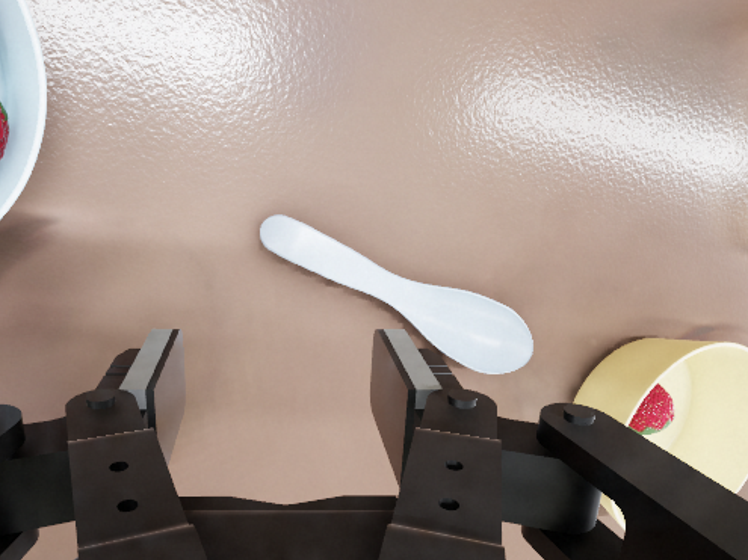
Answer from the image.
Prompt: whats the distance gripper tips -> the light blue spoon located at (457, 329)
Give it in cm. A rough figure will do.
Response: 19

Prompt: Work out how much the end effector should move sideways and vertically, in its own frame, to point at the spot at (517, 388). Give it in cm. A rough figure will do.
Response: right 13 and down 9

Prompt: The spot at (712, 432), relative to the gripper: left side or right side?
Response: right

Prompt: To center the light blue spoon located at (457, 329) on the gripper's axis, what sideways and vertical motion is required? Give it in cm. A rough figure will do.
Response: right 9 and down 5

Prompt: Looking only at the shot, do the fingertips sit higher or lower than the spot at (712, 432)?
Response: higher

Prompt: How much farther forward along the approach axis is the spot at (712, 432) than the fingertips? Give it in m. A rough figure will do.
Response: 0.20

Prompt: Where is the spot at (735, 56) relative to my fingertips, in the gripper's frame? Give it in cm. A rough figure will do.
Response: right 25, up 8 and forward 22

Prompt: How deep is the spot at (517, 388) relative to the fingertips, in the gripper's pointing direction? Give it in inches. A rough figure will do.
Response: 7

